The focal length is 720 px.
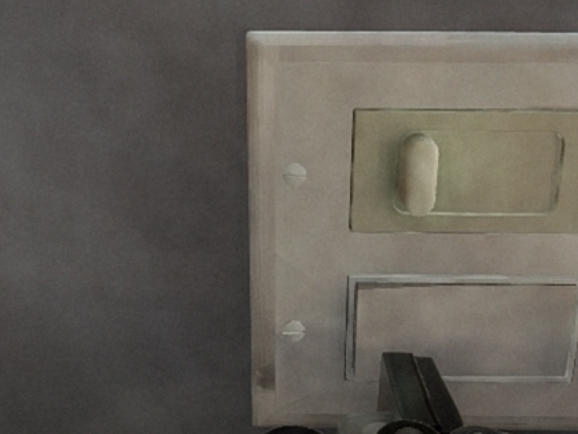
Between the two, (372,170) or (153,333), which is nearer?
(372,170)

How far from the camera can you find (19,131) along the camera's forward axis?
0.649 ft

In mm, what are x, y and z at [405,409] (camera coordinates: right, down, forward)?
(23, 37, 137)

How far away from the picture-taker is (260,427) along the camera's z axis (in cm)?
22.3

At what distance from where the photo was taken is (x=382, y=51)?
18.5cm

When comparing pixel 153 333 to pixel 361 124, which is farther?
pixel 153 333

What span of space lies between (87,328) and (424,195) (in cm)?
10.7

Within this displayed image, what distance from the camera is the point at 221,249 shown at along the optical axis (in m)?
0.207

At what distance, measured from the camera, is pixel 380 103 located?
0.188 metres

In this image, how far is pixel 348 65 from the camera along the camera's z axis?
0.610 feet

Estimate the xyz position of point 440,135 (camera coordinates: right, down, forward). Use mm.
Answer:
(40, -21, 192)

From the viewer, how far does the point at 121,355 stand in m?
0.217

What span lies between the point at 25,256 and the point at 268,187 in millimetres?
74

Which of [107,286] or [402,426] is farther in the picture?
[107,286]

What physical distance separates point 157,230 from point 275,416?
0.067 metres

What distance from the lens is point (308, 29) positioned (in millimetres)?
189

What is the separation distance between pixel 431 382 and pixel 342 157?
0.221 ft
